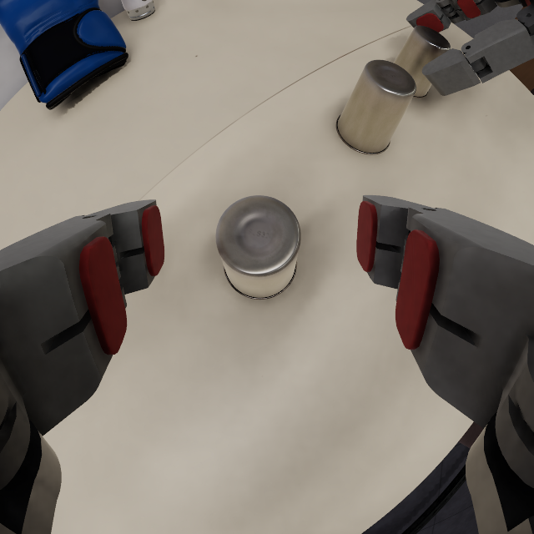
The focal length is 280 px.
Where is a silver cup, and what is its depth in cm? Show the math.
Position in the image: (263, 224)
Opposite edges: (216, 247), (299, 247)
Apparent span = 299 − 216 = 83 px
Real span ≈ 4.4 cm
Depth = focal length × real span ÷ apparent span = 280 × 4.4 ÷ 83 = 14.8 cm
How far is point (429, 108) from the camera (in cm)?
26.6
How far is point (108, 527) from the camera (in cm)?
17.5
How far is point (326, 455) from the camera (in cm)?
20.0
